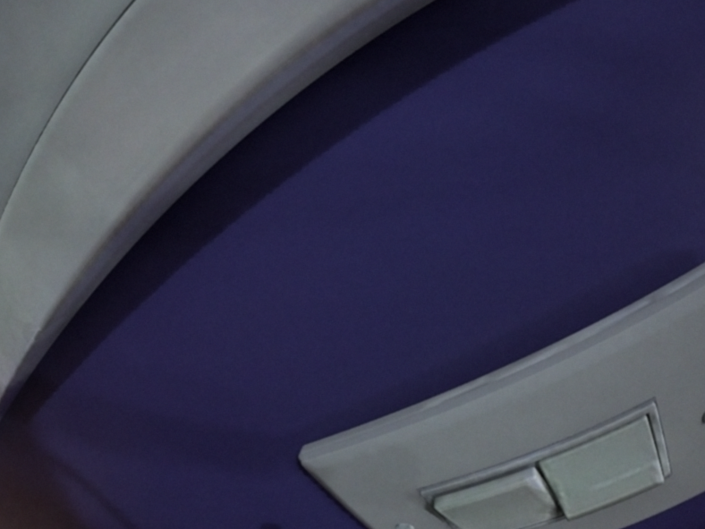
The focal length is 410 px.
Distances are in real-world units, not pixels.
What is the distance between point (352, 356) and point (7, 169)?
0.14 metres

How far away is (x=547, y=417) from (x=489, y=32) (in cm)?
8.4

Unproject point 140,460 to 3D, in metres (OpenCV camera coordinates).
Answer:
(-0.093, 0.082, 0.149)

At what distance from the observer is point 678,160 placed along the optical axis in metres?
0.07

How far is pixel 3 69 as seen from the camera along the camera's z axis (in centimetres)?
9.7

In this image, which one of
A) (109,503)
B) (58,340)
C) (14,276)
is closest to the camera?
(14,276)

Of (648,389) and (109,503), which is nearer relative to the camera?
(648,389)

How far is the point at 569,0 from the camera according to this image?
0.206ft

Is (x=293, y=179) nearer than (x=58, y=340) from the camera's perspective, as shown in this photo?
Yes

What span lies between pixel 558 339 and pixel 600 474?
39 mm

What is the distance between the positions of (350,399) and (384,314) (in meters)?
0.03

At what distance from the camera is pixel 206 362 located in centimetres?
11.6

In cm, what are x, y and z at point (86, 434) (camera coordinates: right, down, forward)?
(-12.6, 7.6, 15.4)

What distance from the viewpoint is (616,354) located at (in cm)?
7.5

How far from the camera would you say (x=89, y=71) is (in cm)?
7.0

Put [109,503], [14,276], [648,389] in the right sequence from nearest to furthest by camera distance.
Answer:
[648,389], [14,276], [109,503]

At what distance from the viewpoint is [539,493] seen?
0.09 metres

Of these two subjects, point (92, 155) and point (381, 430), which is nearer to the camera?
point (92, 155)

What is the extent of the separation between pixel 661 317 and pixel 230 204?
10.0cm

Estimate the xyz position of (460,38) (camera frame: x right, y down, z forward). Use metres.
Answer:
(0.020, -0.045, 0.071)

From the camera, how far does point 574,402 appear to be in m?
0.08

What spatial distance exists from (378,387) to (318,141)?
0.205 ft

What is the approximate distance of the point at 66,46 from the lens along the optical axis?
0.292 feet
